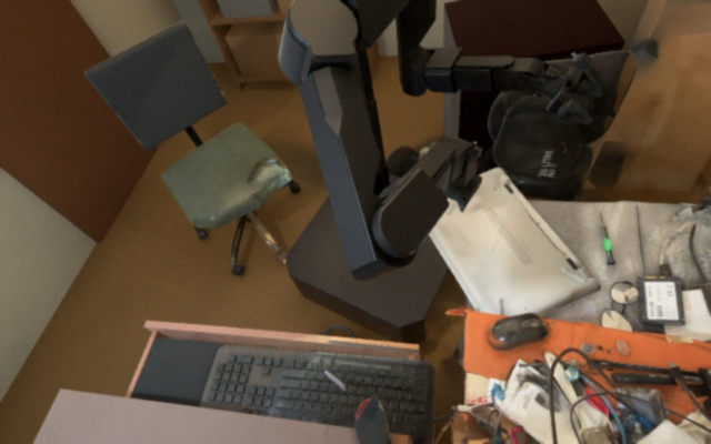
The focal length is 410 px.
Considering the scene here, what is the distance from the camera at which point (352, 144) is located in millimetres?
628

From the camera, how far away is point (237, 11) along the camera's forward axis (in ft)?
7.59

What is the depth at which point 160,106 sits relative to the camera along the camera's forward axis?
163.5cm

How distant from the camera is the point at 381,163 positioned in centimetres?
133.2

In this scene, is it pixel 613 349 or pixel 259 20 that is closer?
pixel 613 349

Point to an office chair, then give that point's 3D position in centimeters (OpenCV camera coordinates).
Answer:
(149, 99), at (-79.4, -47.3, 159.3)

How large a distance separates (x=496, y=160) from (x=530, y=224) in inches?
20.99

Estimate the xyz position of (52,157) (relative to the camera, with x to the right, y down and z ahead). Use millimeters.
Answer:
(-1393, -299, 1904)

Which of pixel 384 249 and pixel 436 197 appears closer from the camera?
pixel 384 249

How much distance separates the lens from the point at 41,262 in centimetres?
191.1

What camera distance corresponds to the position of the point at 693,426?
591 mm

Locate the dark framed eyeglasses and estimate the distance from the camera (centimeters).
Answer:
(609, 319), 80.6 centimeters

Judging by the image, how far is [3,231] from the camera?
1743 mm

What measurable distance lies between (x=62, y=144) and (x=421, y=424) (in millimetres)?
2058

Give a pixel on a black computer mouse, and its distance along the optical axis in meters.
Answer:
(511, 328), 0.697 meters

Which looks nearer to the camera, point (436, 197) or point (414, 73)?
point (436, 197)

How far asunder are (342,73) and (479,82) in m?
0.56

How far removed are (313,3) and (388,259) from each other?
434mm

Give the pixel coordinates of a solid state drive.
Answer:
(664,305)

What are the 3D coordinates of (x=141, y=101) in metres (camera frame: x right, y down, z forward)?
(-0.817, -0.460, 1.580)

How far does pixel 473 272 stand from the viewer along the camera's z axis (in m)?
0.90

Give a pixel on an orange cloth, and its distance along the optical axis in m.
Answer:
(496, 363), 0.696 m
